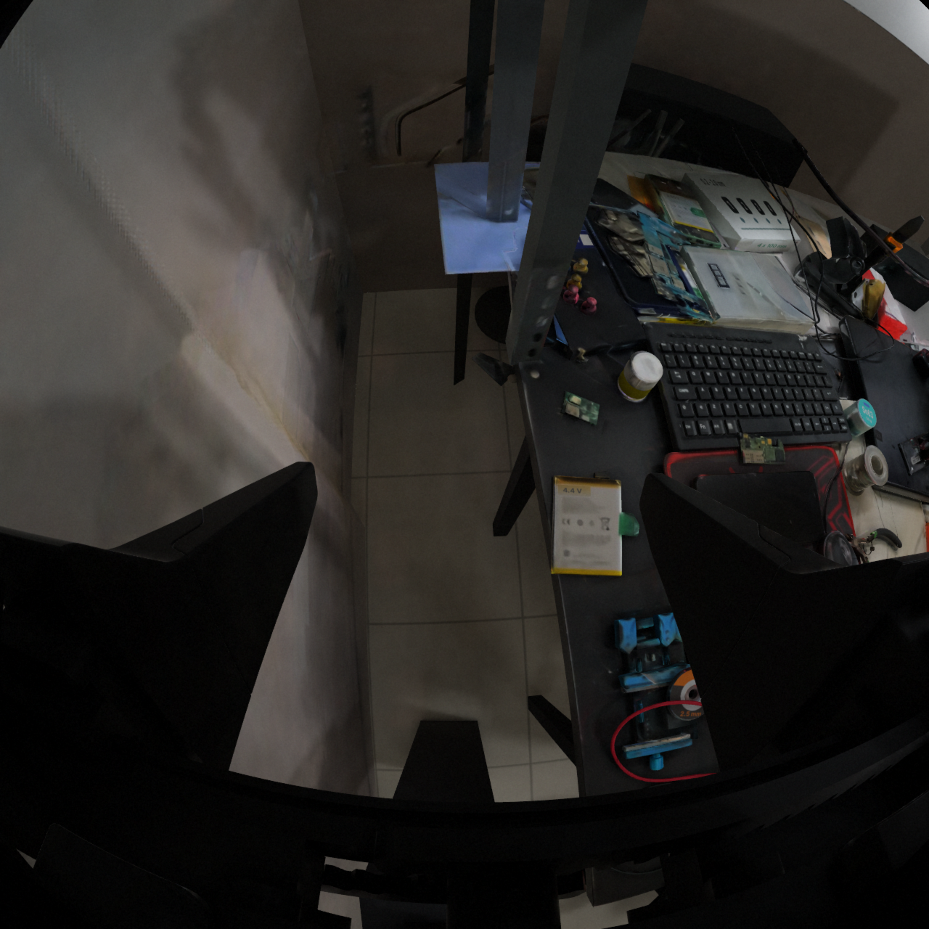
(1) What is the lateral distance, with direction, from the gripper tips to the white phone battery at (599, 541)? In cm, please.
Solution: Close to 11.4 centimeters right.
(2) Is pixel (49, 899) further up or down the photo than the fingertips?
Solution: In the photo, pixel (49, 899) appears further down.
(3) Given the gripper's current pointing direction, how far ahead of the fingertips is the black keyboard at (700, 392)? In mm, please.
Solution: Around 306 millimeters to go.
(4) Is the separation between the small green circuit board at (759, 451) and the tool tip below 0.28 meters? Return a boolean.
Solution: False
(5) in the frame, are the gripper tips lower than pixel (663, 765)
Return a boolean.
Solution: False.
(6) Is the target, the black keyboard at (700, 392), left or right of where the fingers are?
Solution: right
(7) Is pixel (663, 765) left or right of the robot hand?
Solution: Hmm, right.
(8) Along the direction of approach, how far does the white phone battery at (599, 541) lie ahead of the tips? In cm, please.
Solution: About 21.1 centimeters.
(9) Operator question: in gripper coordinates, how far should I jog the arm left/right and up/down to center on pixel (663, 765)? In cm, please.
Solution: To center pixel (663, 765) on the tool axis, the gripper moves 17.0 centimeters right and 31.9 centimeters down.
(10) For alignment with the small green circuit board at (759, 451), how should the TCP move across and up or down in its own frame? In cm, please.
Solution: The sideways and vertical offset from the gripper's axis to the small green circuit board at (759, 451) is 30.0 centimeters right and 11.5 centimeters down.
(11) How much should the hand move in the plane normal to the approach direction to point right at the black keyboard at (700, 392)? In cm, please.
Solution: Move the gripper 23.7 centimeters right and 7.1 centimeters down.
